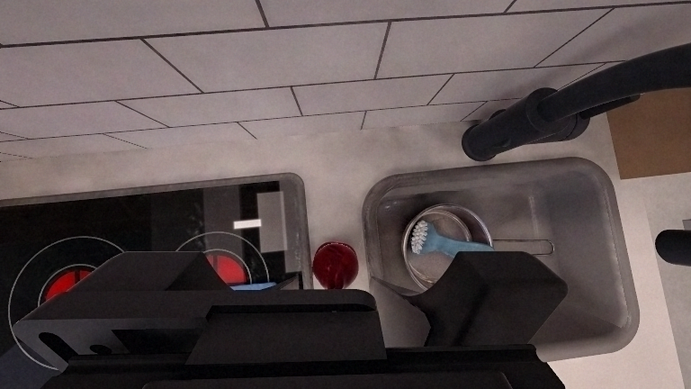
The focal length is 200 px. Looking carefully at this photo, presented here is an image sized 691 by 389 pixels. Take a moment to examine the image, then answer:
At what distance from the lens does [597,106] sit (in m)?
0.14

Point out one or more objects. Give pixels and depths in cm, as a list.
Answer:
- light blue utensil [420, 236]: 22.2 cm

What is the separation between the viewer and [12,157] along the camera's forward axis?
0.573ft

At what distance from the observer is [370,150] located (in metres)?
0.19

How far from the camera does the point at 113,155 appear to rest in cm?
18.5

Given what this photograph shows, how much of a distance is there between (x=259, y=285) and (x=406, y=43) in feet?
0.64

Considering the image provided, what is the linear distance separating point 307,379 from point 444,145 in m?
0.21

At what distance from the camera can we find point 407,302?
8.1 centimetres

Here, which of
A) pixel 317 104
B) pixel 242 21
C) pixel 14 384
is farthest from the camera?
pixel 14 384

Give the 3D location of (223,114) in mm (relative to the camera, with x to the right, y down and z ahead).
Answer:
(-86, -56, 142)

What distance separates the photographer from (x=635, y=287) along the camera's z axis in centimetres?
19.2

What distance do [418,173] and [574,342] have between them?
0.21 metres

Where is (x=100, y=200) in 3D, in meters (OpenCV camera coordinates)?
(-0.216, 0.005, 0.177)

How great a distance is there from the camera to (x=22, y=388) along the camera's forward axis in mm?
163

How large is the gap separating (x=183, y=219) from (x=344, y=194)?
145 mm

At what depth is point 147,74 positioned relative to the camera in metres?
0.10

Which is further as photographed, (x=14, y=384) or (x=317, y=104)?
(x=14, y=384)

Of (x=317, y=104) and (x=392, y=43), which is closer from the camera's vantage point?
(x=392, y=43)
